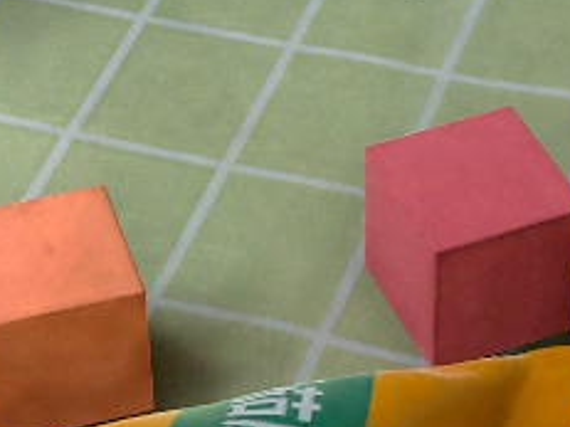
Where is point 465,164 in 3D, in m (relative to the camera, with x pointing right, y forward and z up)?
(0.038, 0.524, 0.010)

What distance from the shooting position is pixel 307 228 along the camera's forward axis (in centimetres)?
56.2

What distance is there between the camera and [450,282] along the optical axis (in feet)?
1.68

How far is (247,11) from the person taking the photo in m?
0.62

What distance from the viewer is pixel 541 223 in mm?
511

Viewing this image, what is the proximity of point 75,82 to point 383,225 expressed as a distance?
10.8 cm

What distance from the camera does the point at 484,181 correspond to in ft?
1.71

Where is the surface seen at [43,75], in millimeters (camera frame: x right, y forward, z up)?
(-59, 606, 34)

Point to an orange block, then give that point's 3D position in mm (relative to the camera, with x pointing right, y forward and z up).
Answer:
[85,331], at (-40, 500, -24)

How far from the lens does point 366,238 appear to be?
0.55 meters

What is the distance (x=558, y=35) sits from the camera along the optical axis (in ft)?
2.01

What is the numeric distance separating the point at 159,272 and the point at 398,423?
16.3 cm

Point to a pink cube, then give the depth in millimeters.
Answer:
[437,243], 506 millimeters

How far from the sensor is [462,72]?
0.60 meters
